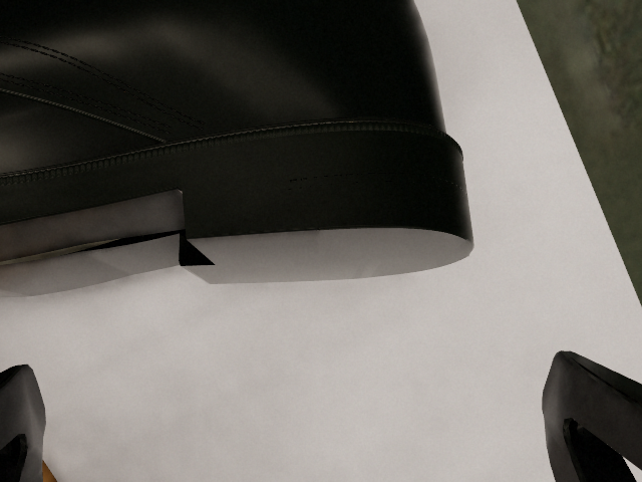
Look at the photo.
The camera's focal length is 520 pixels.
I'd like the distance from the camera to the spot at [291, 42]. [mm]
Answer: 136 millimeters
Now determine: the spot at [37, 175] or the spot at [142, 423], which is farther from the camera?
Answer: the spot at [142, 423]
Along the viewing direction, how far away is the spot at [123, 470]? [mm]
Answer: 246 millimeters
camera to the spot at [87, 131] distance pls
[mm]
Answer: 134 millimeters
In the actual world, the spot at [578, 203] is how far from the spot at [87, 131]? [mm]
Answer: 211 millimeters
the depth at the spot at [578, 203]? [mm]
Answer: 243 millimeters
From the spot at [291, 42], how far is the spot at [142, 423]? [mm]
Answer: 191 millimeters
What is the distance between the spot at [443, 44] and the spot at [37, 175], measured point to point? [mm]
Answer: 170 millimeters
